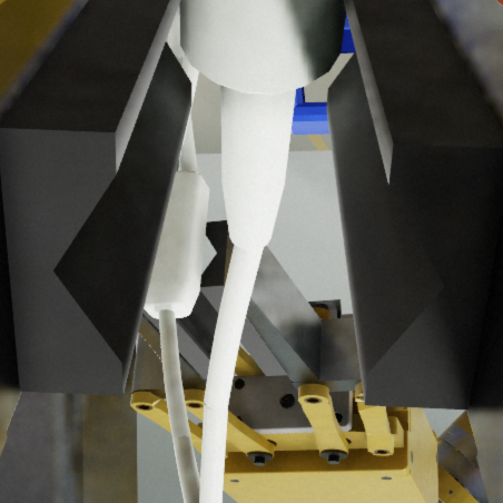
Q1. How do I get my jaws over to the white cable at x=233, y=304? Need all three directions.
A1. 4 millimetres left, then 44 millimetres down, then 9 millimetres forward

